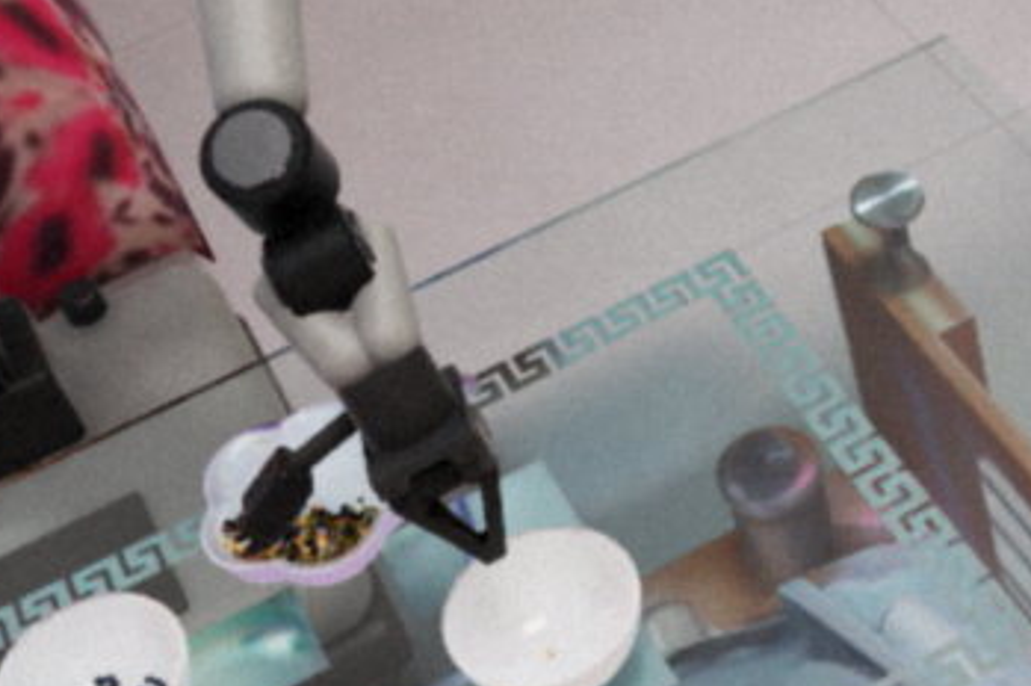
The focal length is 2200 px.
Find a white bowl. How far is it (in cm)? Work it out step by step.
Position in the image: (571, 566)
Opposite edges: (443, 616), (640, 616)
Apparent size = 640 - 443 = 197 px
True size ≈ 12.3 cm
Depth = focal length * true size / apparent size = 2200 * 12.3 / 197 = 137.4 cm
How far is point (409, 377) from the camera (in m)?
1.222
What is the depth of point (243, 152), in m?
1.200
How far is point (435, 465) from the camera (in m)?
1.254
